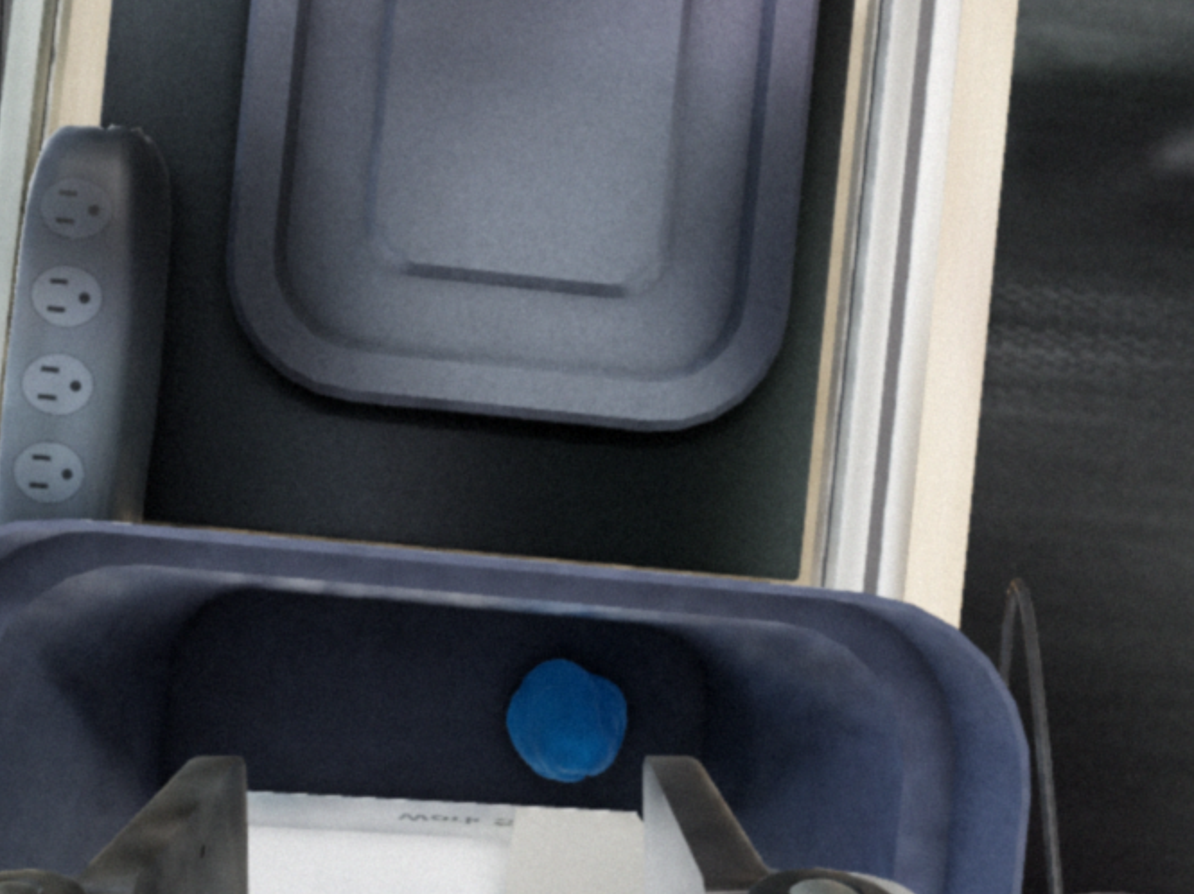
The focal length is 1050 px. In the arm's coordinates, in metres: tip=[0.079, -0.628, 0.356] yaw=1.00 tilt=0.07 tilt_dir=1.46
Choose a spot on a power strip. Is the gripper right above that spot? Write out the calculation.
Power strip: pixel (110, 356)
Spot straight below the gripper: (441, 592)
Error right in the picture ≈ -0.149 m
Error up in the picture ≈ 0.095 m
Picture right, in the arm's axes = (cos(yaw), sin(yaw)) = (cos(1.00), sin(1.00)) = (0.540, 0.841)
Picture up, in the arm's axes = (-sin(yaw), cos(yaw)) = (-0.841, 0.540)
Move = error right × picture right + error up × picture up = -0.149 × (0.540, 0.841) + 0.095 × (-0.841, 0.540) = (-0.160, -0.074) m
New position = tip + move = (0.079, -0.628) + (-0.160, -0.074) = (-0.081, -0.702) m
Length of the move = √((-0.160)² + (-0.074)²) = 0.176 m
Lined up (within 0.02 m)? 0.176 ≥ 0.02, so no
